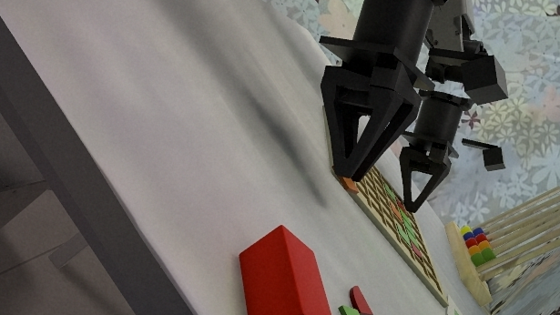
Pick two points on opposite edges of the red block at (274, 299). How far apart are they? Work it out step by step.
Physical size: about 4.1 cm
Edge pixels: (246, 308), (323, 286)
Size in pixels = sqrt((323 - 246)^2 + (308 - 286)^2) = 80 px
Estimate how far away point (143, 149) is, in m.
0.298
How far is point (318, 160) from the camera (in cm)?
60.6
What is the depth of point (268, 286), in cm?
28.8
